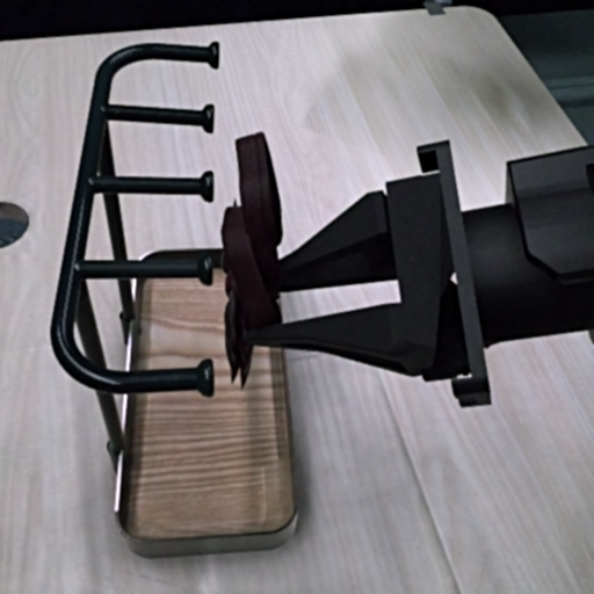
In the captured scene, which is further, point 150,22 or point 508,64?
point 150,22

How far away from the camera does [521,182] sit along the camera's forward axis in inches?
9.89

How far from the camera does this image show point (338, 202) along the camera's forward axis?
1.766ft

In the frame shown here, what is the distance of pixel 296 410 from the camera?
0.424m

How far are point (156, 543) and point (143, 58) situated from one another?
9.74 inches

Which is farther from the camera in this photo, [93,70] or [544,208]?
[93,70]

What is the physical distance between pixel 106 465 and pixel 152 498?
40 mm

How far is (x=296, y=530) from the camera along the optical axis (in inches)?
14.88

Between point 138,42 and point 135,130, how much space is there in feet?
0.444

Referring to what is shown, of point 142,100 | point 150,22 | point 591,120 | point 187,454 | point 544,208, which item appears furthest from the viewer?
point 591,120

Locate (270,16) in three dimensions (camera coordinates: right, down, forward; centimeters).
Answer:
(-6.0, -64.7, 151.3)

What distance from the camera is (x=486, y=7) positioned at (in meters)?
1.625

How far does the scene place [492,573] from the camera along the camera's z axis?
0.370 metres

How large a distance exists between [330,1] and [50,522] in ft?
4.655

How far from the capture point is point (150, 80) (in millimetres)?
620

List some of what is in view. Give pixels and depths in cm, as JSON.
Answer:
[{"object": "black hook rack", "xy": [175, 446], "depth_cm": 39.5}, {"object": "dark red bow tie", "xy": [254, 266], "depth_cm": 26.8}]

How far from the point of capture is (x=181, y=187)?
10.69 inches

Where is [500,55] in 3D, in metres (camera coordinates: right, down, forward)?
(0.211, -0.251, 0.680)
